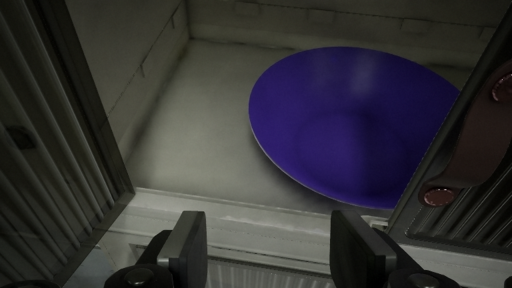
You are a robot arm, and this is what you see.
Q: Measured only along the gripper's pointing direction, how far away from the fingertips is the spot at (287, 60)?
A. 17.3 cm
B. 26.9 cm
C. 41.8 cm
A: B.
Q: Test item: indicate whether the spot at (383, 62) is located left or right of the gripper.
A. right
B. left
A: A.
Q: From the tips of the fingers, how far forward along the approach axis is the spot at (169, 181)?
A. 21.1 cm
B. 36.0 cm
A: A.
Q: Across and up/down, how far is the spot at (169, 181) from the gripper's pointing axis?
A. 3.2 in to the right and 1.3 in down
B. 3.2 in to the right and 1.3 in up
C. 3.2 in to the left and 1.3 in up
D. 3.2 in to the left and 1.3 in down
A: D.
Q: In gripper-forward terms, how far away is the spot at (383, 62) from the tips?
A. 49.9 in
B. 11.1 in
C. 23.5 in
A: B.
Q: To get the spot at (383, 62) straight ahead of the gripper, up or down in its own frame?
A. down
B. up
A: B.
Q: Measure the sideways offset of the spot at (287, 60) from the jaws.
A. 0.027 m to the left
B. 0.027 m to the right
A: B.
